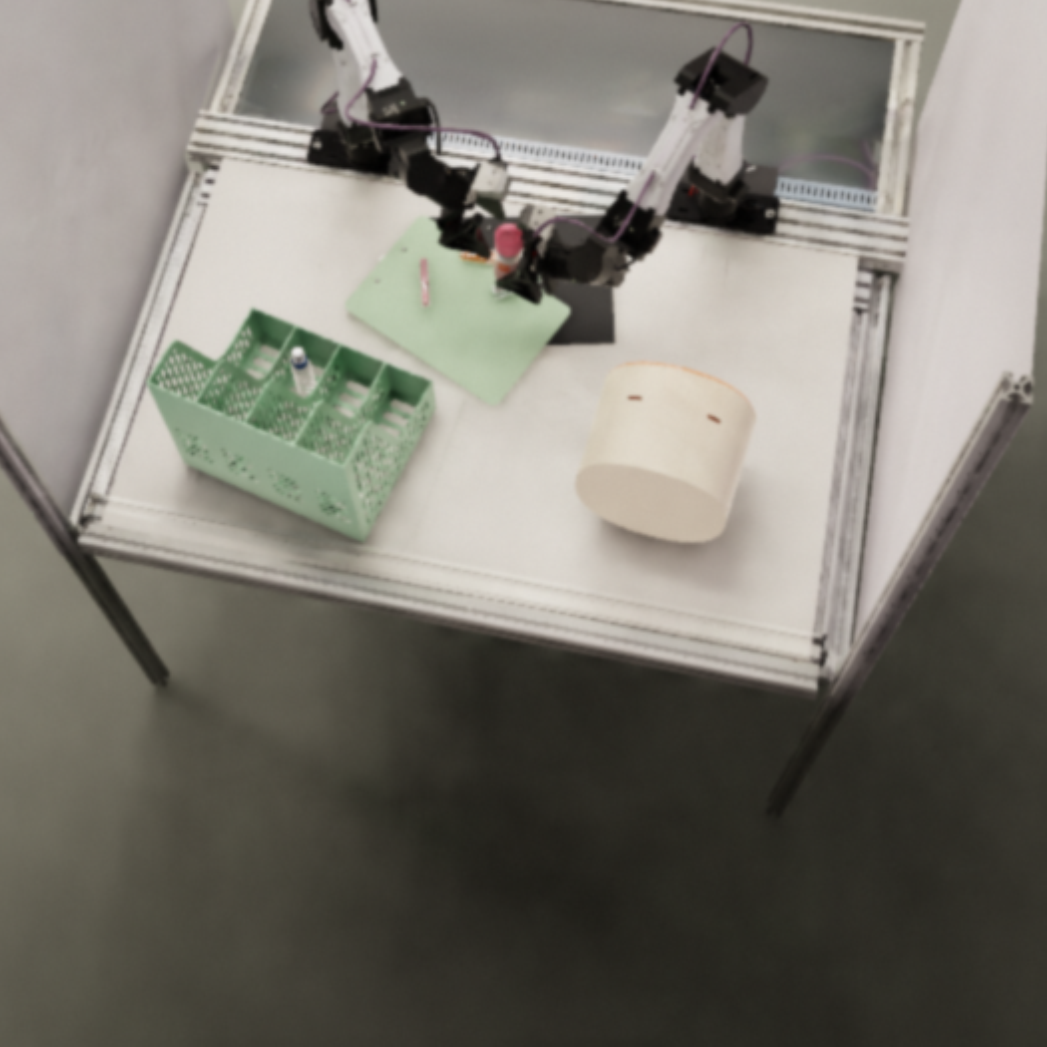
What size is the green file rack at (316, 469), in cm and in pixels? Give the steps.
Physical size ≈ 41.4 cm
Edge pixels: (161, 357), (404, 464)
Apparent size = √((404 − 161)² + (464 − 357)²) = 266 px
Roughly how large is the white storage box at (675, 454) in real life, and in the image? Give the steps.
Physical size ≈ 22.1 cm
Edge pixels: (590, 429), (739, 473)
Apparent size = √((739 − 590)² + (473 − 429)²) = 155 px
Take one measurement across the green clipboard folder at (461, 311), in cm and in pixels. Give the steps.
Physical size ≈ 31.5 cm
Edge pixels: (380, 257), (534, 359)
Apparent size = √((534 − 380)² + (359 − 257)²) = 185 px
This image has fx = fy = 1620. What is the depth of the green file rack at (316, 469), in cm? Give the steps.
Distance = focal length × physical size ÷ apparent size = 1620 × 41.4 ÷ 266 = 252.1 cm
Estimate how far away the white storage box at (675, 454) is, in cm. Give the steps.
Distance = focal length × physical size ÷ apparent size = 1620 × 22.1 ÷ 155 = 231.0 cm
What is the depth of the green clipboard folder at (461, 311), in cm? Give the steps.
Distance = focal length × physical size ÷ apparent size = 1620 × 31.5 ÷ 185 = 275.8 cm
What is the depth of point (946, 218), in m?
2.28
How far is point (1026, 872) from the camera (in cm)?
295.2
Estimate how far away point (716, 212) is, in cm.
267.9
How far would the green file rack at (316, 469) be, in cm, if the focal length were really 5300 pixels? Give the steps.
Distance = focal length × physical size ÷ apparent size = 5300 × 41.4 ÷ 266 = 824.9 cm
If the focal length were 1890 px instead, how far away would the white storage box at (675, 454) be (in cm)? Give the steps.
Distance = focal length × physical size ÷ apparent size = 1890 × 22.1 ÷ 155 = 269.5 cm
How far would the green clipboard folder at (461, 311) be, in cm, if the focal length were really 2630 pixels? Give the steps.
Distance = focal length × physical size ÷ apparent size = 2630 × 31.5 ÷ 185 = 447.8 cm
